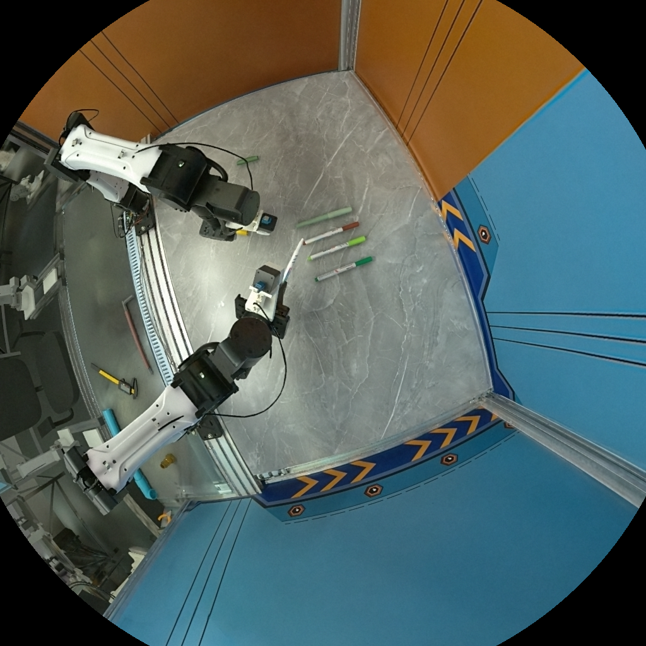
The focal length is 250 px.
What's the as-the-crow-flies distance from the caliper near (x=125, y=387) to the spot at (x=458, y=167) (mm)? Just the number. -> 1058
What's the straight distance from the spot at (x=292, y=86) over to the spot at (x=324, y=88) (mm)? Just the number. -> 105
What distance separates the spot at (x=458, y=167) from the camera (mm)? Just the number. -> 438
Depth to the spot at (x=237, y=113), please. Answer in mm. Just the number. -> 560
Camera-wise, the spot at (x=334, y=538) or the spot at (x=292, y=86), which is closer? -> spot at (x=334, y=538)
Give me the depth of the caliper near (x=125, y=387). Answer in mm. Just the number. -> 575
Distance from the spot at (x=319, y=284) to the spot at (x=334, y=538) (mm)? Just the number. -> 562
